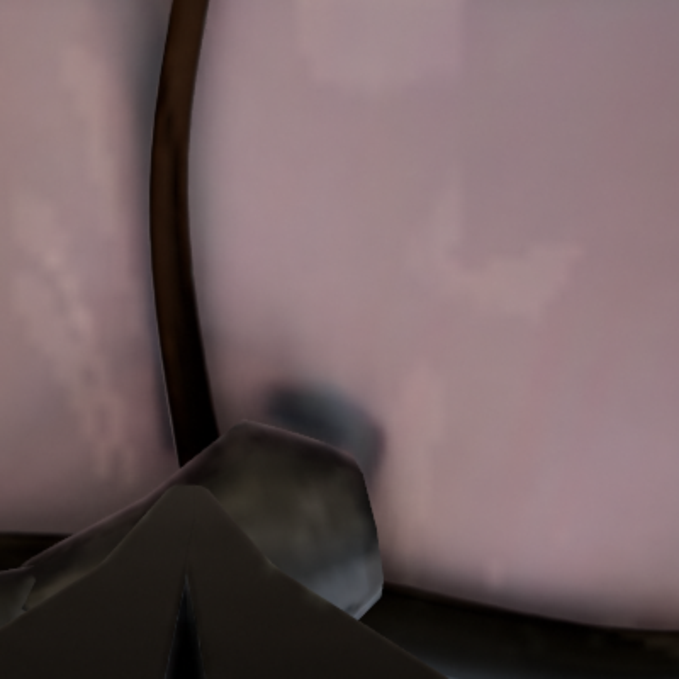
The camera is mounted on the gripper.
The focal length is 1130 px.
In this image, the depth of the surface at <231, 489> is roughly 17.2 cm.
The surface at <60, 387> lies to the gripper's left.
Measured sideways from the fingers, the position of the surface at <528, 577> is 5.6 cm right.
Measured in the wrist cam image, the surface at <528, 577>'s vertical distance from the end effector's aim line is 4.0 cm down.
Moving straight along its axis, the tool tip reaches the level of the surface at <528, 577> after 4.3 cm.
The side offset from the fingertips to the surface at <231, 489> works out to 0.6 cm right.
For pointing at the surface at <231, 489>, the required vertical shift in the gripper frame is down.
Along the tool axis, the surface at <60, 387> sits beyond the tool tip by 5.4 cm.
